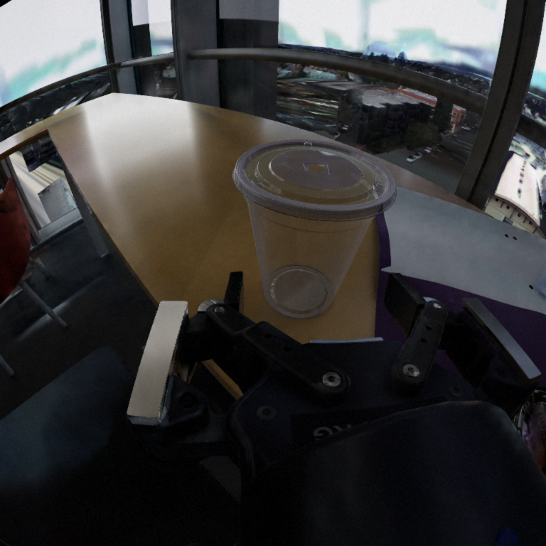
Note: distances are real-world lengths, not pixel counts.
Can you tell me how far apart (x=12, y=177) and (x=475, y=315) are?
1.328 m

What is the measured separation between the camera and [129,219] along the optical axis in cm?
32.1

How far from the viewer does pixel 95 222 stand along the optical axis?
1.540 metres

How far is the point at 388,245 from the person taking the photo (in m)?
0.275

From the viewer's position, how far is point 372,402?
7.2 cm

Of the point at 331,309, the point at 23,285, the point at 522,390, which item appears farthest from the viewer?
the point at 23,285

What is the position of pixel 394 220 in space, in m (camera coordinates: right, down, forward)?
(0.150, -0.065, 0.322)

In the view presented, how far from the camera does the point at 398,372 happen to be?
0.074m

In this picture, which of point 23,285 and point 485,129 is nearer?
point 485,129

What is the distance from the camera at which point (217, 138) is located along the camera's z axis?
51.2 centimetres

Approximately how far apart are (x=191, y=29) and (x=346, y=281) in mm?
1054

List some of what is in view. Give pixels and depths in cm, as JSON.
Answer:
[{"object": "chair", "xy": [15, 240], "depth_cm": 68.5}, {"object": "plastic cup", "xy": [279, 179], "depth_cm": 14.9}]

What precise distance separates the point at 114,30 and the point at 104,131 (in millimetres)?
1250

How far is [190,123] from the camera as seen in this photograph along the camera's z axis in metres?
0.602

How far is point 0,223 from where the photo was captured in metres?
0.582

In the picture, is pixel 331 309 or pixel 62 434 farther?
pixel 331 309

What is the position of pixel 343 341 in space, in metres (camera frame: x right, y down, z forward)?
(0.026, 0.026, 0.101)

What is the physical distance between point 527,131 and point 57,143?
113.6cm
